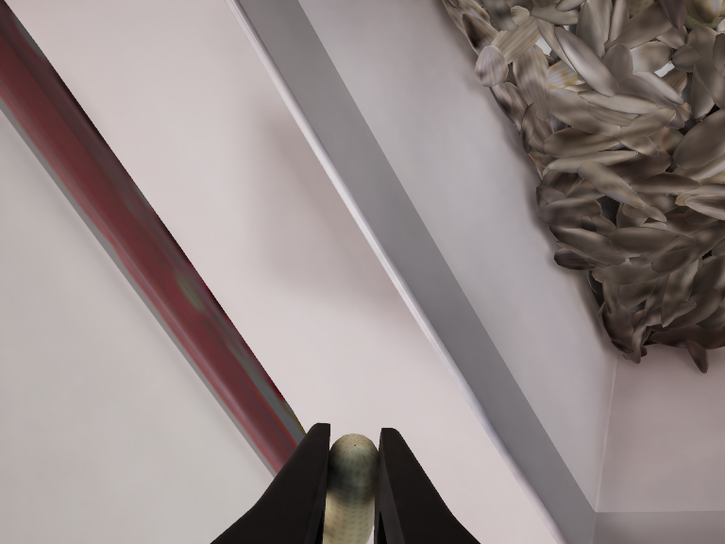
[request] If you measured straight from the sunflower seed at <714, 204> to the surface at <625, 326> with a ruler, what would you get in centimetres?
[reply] 4.3 centimeters
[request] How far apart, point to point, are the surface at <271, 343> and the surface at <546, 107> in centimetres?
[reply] 19.4 centimeters
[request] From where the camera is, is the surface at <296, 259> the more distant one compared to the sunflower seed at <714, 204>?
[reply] Yes
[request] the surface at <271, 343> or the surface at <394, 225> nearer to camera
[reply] The surface at <394, 225>
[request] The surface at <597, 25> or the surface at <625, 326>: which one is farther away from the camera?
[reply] The surface at <625, 326>
